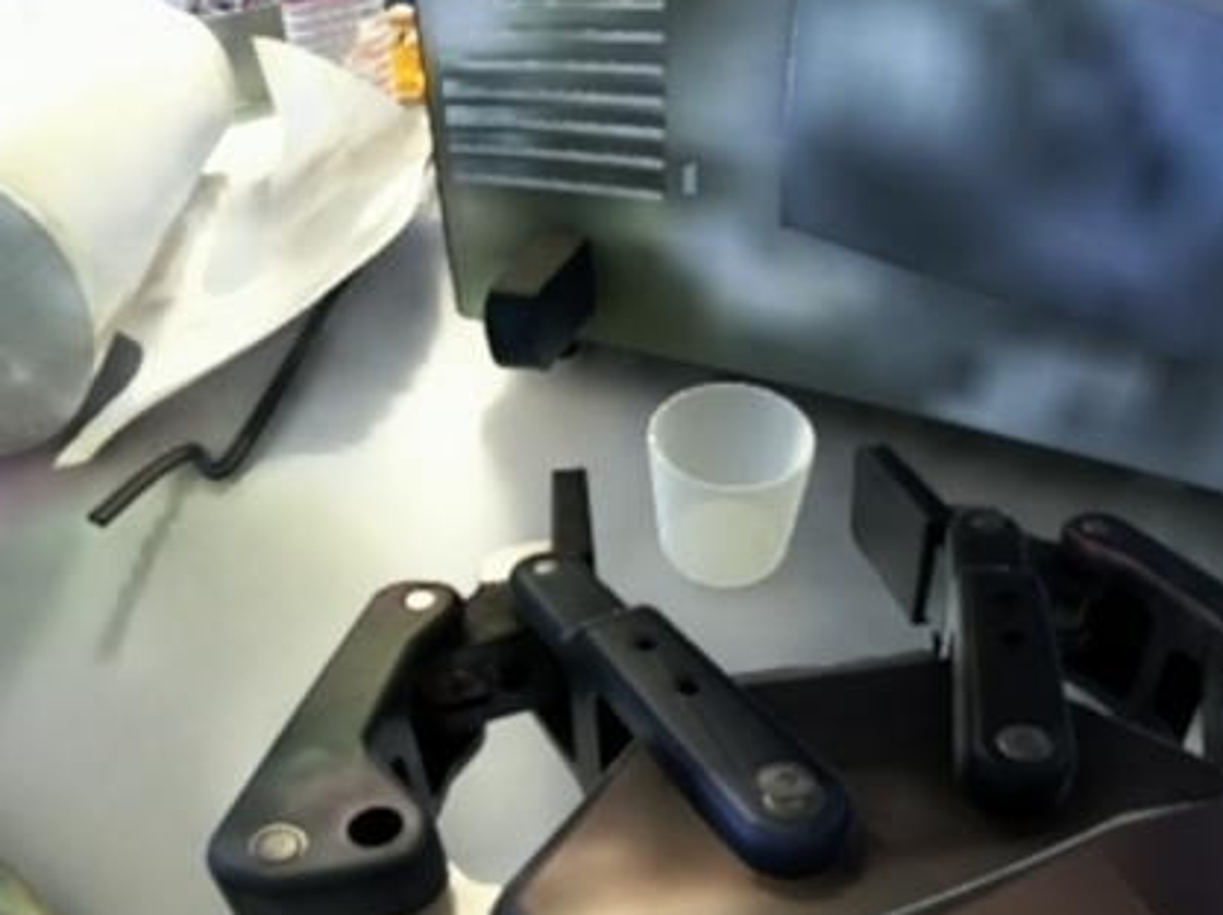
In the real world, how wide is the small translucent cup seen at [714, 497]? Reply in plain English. roughly 0.034 m
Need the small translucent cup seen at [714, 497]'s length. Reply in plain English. Looks like 0.051 m.
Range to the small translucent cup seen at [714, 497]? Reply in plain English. Maybe 0.180 m.
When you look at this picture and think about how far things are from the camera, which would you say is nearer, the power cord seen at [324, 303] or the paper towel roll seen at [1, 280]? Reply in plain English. The paper towel roll, it seems.
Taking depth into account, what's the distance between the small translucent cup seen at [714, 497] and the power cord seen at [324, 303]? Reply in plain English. Just about 0.207 m.
